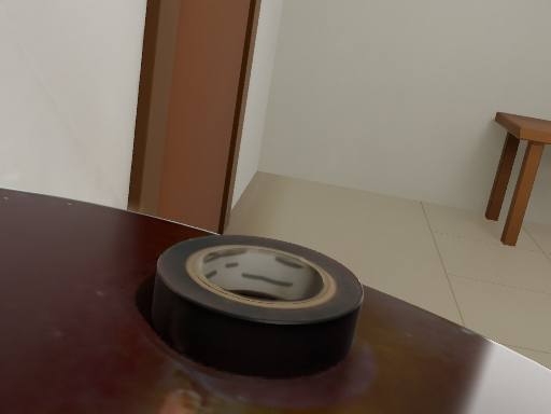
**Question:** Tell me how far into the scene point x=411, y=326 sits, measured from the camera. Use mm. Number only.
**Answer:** 218

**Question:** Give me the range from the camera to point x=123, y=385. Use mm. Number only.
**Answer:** 160

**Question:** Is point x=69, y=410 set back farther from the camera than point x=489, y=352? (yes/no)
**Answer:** no

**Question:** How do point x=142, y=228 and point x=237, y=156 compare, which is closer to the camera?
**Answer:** point x=142, y=228

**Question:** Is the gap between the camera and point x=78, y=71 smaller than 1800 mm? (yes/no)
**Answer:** yes

